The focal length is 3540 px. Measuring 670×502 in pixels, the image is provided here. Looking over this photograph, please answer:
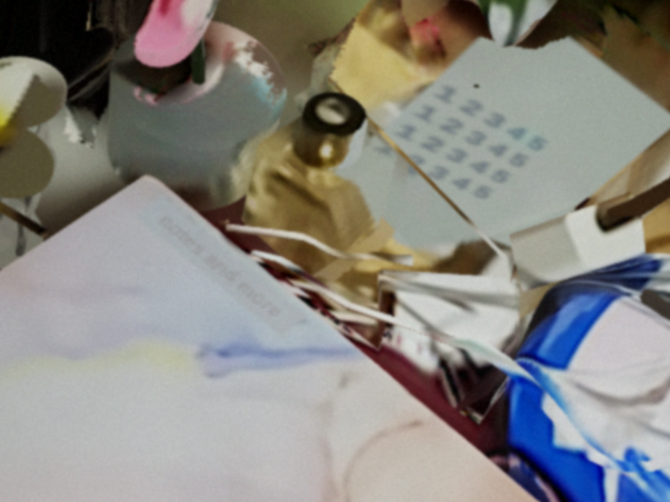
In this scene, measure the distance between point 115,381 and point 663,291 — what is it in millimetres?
191

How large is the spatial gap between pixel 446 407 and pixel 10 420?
0.160 metres

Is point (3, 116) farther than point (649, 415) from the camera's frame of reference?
Yes

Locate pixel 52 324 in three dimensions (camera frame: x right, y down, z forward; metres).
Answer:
(-0.094, 0.025, 1.186)

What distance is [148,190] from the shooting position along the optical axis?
123.1 cm

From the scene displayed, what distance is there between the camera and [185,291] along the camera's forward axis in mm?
1205

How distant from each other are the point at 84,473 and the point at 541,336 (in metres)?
0.158

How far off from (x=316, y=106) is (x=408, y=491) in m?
0.155

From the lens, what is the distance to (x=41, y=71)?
126.2 centimetres

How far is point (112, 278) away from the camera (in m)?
1.203

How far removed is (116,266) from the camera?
120.7 cm

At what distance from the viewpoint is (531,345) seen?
3.855 feet

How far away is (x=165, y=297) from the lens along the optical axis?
1.202 m

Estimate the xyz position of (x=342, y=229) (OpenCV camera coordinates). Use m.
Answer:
(0.003, -0.008, 1.265)

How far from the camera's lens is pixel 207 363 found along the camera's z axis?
3.891 ft

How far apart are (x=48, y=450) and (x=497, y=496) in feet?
0.488

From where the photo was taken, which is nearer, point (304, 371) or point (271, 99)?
point (304, 371)

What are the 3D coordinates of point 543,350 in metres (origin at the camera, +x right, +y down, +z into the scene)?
(0.069, 0.033, 1.169)

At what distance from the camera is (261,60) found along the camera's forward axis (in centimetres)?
128.4

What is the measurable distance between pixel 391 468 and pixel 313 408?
0.034 m

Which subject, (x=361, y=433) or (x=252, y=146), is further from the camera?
(x=252, y=146)
